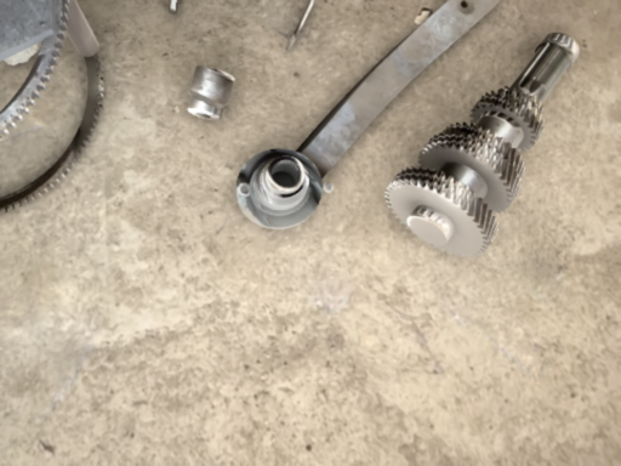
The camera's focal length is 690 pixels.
<question>Is it the case that the leaf spring bar at <340, 120> lies farther from the camera than the steel ring gear stand at <16, 26>? Return a boolean.</question>
<answer>True</answer>
<question>Distance from camera to the silver large socket at <206, 85>: does it exceed 54 centimetres? Return a boolean.</question>
<answer>True</answer>
<question>Compute the norm of the vector from the steel bearing hub at <289, 181> to the leaf spring bar at <340, 120>. In centimeters, please.</question>
<answer>15.6</answer>
<question>Could you estimate how far the steel gear cluster shaft at <449, 187> is from the camera? In centimeters, please.</question>
<answer>96.5</answer>
<question>How much distance separates the camera from the steel bearing hub at <289, 181>? In centimeters, please.</question>
<answer>103.6</answer>
<question>the camera and the point at <84, 84> more than 200 centimetres apart? Return a boolean.</question>
<answer>False</answer>
